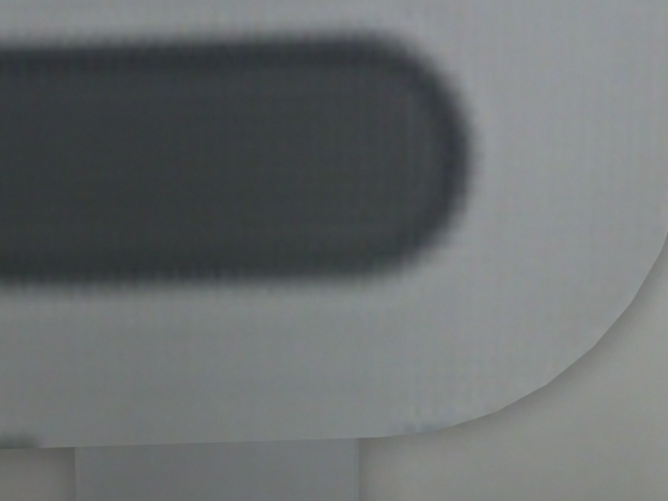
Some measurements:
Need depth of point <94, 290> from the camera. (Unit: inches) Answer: Approximately 4.2 inches.
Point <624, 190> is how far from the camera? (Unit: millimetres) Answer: That's 111 millimetres.
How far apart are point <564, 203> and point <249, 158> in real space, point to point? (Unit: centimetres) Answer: Estimated: 2.7 centimetres.
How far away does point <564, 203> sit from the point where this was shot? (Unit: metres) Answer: Maybe 0.111 metres.
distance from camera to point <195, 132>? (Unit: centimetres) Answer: About 10.7 centimetres from the camera.
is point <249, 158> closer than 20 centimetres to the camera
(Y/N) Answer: Y
